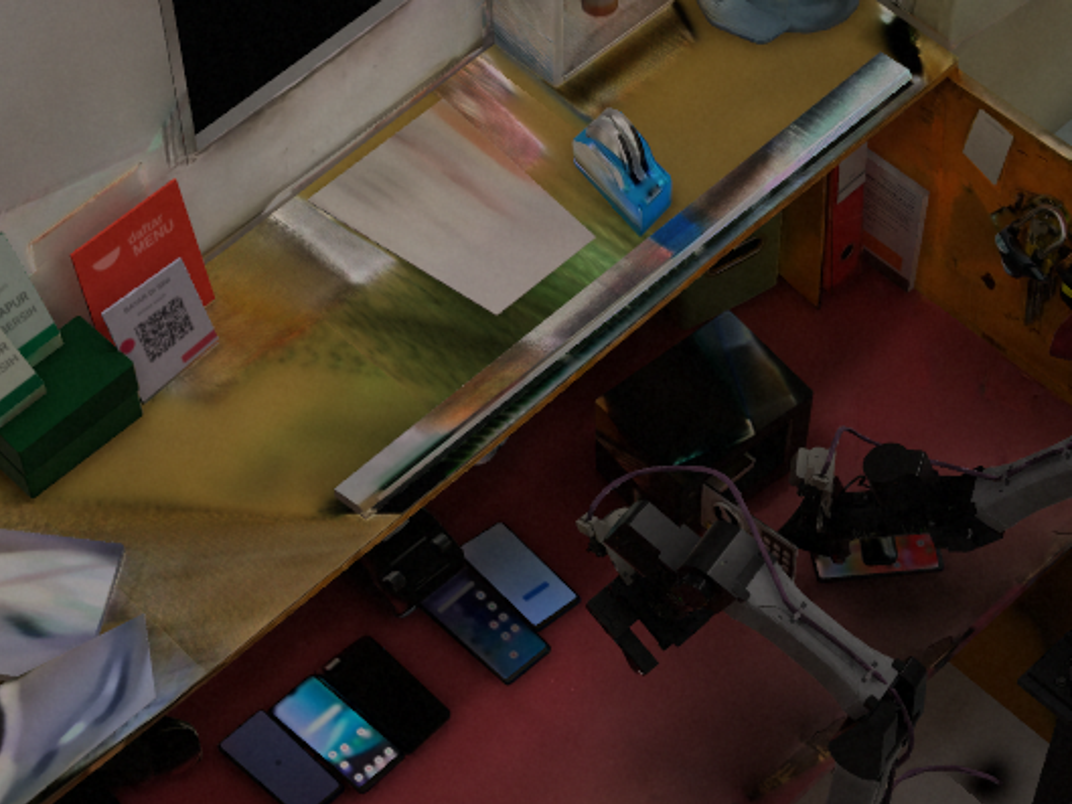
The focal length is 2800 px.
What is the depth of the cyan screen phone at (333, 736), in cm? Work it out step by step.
Actual span: about 7.7 cm
Opposite edges: (316, 757), (356, 710)
Span in pixels = sqrt((356 - 316)^2 + (757 - 710)^2) = 62 px
Depth = focal length * actual span / span in pixels = 2800 * 7.7 / 62 = 347.7 cm
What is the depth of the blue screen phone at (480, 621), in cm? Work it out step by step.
Actual span: about 16.1 cm
Opposite edges: (441, 585), (531, 668)
Span in pixels = sqrt((531 - 441)^2 + (668 - 585)^2) = 122 px
Depth = focal length * actual span / span in pixels = 2800 * 16.1 / 122 = 369.5 cm
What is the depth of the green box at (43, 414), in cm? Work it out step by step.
Actual span: about 17.0 cm
Opposite edges: (4, 454), (113, 345)
Span in pixels = sqrt((113 - 4)^2 + (454 - 345)^2) = 154 px
Depth = focal length * actual span / span in pixels = 2800 * 17.0 / 154 = 309.1 cm
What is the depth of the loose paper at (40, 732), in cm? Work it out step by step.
Actual span: about 11.1 cm
Opposite edges: (1, 684), (69, 767)
Span in pixels = sqrt((69 - 1)^2 + (767 - 684)^2) = 107 px
Depth = focal length * actual span / span in pixels = 2800 * 11.1 / 107 = 290.5 cm
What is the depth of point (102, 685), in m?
2.94
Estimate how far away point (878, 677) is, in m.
2.86
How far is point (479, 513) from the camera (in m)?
3.57
